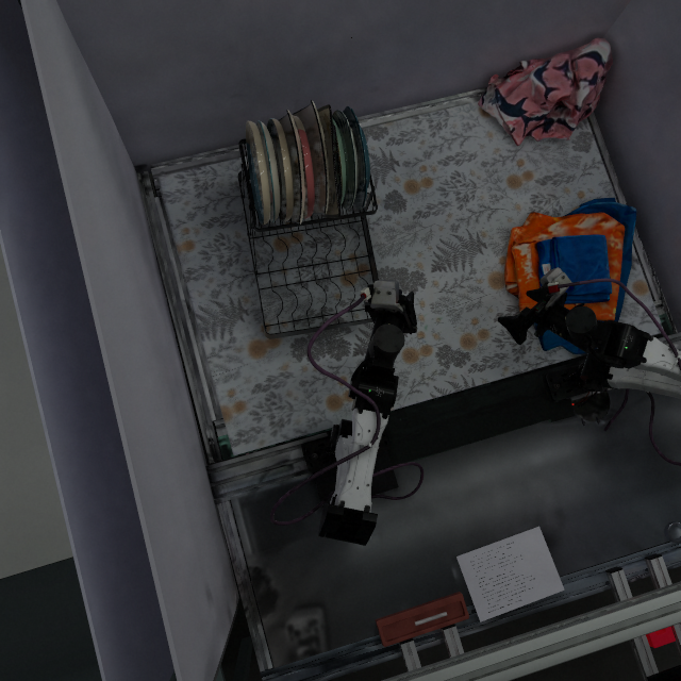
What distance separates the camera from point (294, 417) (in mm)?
1767

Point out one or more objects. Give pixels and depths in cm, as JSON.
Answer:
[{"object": "cream round plate", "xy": [254, 152], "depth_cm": 155.4}, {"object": "black dish rack", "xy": [363, 218], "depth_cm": 179.8}, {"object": "blue cloth", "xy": [611, 204], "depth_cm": 187.3}, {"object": "pink cloth", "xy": [555, 85], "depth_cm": 183.3}]

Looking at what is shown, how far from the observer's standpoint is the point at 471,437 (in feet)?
5.886

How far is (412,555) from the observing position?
5.692ft

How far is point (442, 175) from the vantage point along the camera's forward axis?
1.911 metres

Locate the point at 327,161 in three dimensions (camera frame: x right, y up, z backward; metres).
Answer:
(-0.026, 0.348, -1.471)

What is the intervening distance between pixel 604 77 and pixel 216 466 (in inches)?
53.26

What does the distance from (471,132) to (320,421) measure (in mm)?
834

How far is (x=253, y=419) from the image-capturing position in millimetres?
1758

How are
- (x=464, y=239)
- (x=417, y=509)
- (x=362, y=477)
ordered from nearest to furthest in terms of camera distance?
(x=362, y=477) < (x=417, y=509) < (x=464, y=239)

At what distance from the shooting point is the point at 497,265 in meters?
1.879

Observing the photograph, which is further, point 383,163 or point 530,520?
point 383,163

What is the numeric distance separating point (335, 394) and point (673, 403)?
828mm

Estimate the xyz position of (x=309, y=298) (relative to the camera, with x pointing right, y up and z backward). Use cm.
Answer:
(-7.5, 10.1, -182.3)

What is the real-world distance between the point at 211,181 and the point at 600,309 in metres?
0.992

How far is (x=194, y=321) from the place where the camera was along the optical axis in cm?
181.2

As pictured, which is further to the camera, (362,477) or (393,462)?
(393,462)

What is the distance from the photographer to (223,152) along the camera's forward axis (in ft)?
6.240
